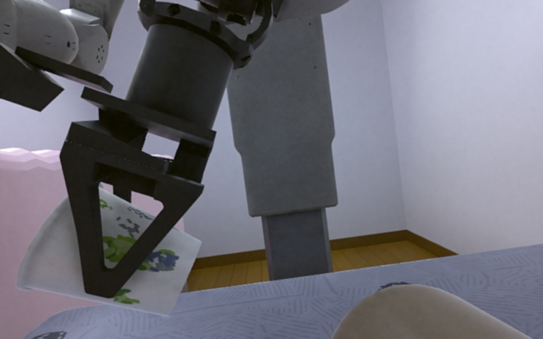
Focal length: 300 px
Please tell me whether the point at (50, 83) or the point at (17, 278) is farther from the camera.
The point at (50, 83)
More than 30 cm between the camera and the point at (139, 166)? Reply YES or NO.
NO
Tell me the distance between the camera and the point at (335, 283).
31.2 cm
Estimate the real-world distance between the point at (267, 114) and the point at (151, 268).
40.1 cm
closer one? the point at (267, 114) / the point at (264, 2)
The point at (264, 2)
How far into the scene is the point at (151, 268), counting from the camera?
17.2 cm
how far is the point at (50, 83) from the point at (139, 166) in real life
10.2 cm
